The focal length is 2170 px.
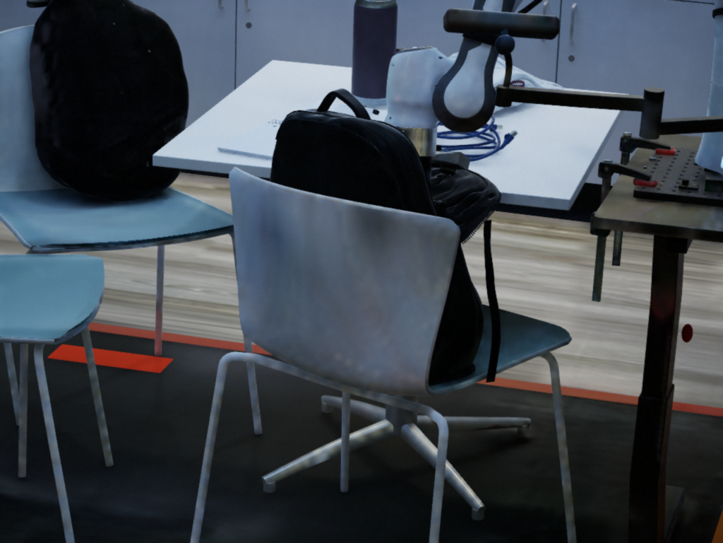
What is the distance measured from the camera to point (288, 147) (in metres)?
3.572

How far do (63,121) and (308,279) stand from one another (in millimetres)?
1106

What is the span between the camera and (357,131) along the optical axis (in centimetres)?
346.0

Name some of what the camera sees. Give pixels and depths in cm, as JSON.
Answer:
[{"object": "blue coiled cable", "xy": [493, 128], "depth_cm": 411.0}, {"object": "chair", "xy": [74, 287], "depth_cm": 401.3}]

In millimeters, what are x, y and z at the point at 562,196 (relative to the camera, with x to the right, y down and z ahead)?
(347, -129, 3746)

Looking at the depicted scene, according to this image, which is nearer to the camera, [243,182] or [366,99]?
[243,182]

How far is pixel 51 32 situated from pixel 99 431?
2.733ft

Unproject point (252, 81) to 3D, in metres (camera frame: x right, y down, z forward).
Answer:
(-0.223, -0.387, 4.421)

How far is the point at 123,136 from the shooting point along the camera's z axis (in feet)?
14.641

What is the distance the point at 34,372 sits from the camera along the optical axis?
479.9 centimetres

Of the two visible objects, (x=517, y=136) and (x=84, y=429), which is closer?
(x=517, y=136)

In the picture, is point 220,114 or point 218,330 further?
point 218,330

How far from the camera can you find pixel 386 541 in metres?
4.072

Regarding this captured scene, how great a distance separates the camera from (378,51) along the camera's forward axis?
4228 millimetres

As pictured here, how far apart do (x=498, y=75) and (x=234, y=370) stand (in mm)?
1003

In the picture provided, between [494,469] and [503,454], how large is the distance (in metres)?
0.078

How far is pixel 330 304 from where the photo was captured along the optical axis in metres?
3.567

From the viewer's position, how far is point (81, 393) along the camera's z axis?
4695 millimetres
